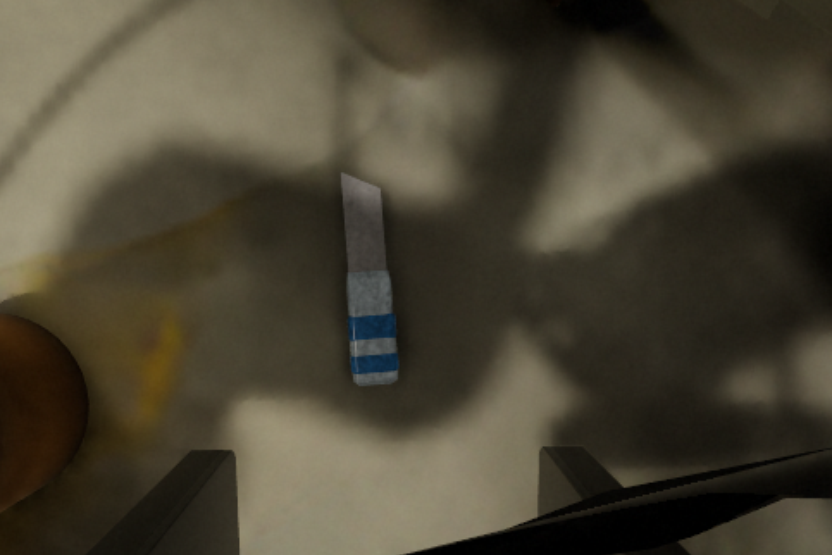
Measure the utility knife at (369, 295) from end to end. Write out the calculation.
Physical span ≈ 9.4 cm
Edge pixels: (360, 181), (376, 384)
Apparent span = √((376 - 360)² + (384 - 181)²) = 204 px
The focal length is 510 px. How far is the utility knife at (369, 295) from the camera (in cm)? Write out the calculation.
Distance from the camera = focal length × physical span / apparent span = 510 × 9.4 / 204 = 23.5 cm
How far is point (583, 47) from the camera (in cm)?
24.3
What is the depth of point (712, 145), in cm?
24.6
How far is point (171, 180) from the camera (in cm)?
23.9
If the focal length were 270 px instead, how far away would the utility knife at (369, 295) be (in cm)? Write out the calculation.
Distance from the camera = focal length × physical span / apparent span = 270 × 9.4 / 204 = 12.4 cm
